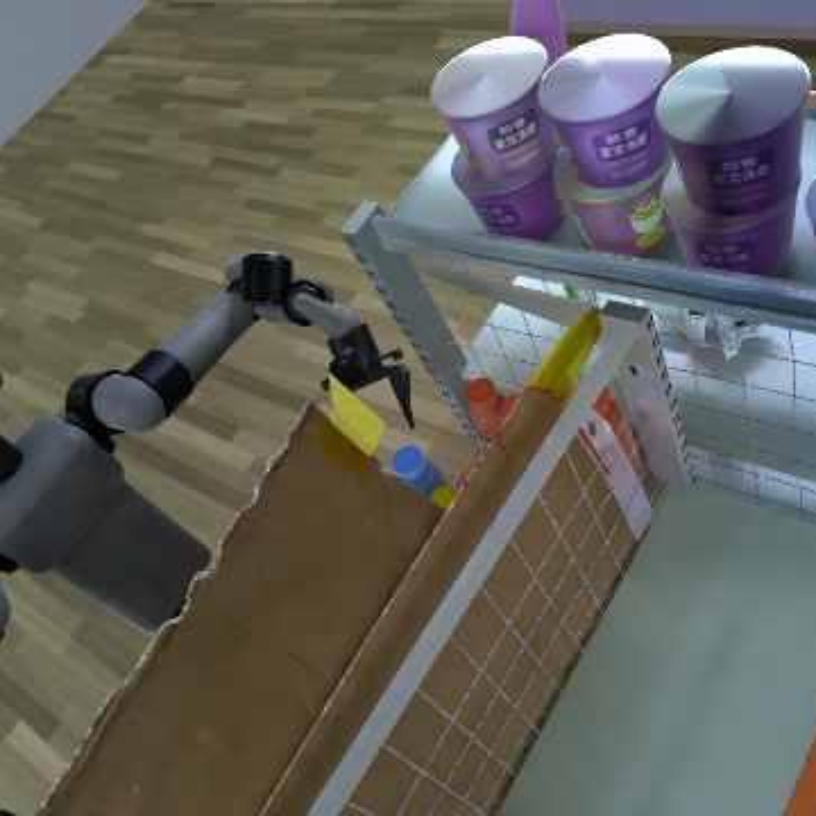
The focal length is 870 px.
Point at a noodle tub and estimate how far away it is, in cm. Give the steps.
Pixel: (724, 116)
Opposite edges: (716, 52), (775, 203)
Size in pixels = √((775 − 716)² + (203 − 52)²) = 162 px
Physical size ≈ 15.8 cm
Depth = focal length × physical size ÷ size in pixels = 870 × 15.8 ÷ 162 = 84.9 cm
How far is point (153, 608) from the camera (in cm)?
145.0
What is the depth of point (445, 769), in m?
1.004
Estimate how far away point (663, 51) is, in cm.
88.1
